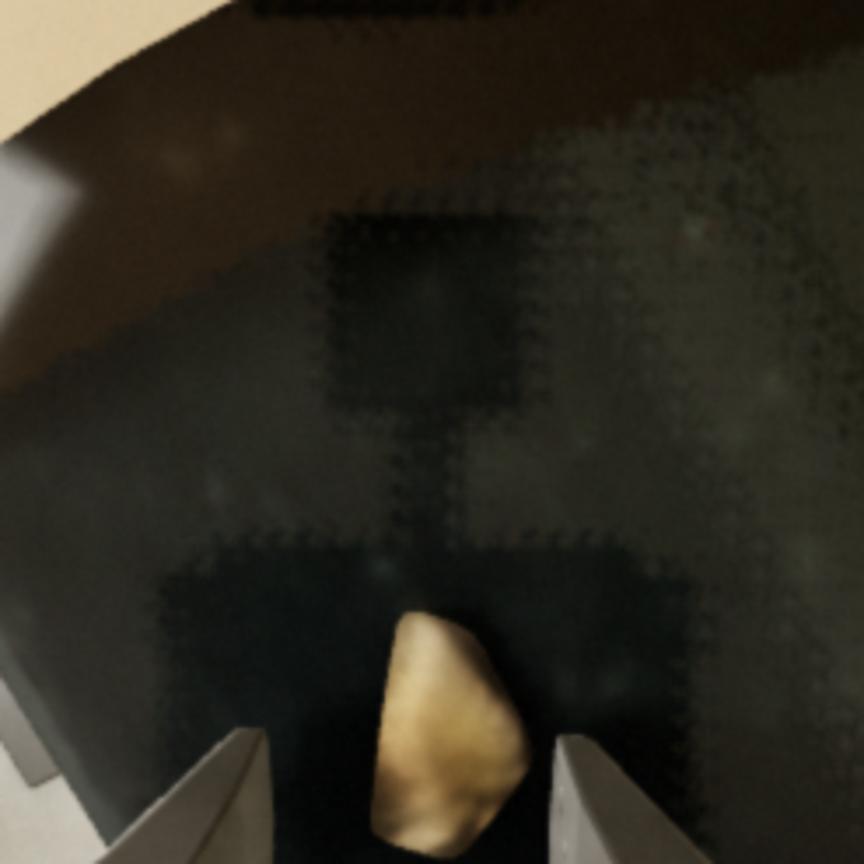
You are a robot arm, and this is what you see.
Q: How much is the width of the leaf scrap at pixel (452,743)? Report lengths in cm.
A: Approximately 1.6cm.
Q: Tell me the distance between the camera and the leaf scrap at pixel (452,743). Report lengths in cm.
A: That's 11.8cm.
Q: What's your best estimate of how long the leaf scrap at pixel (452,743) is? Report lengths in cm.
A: About 2.4cm, I think.
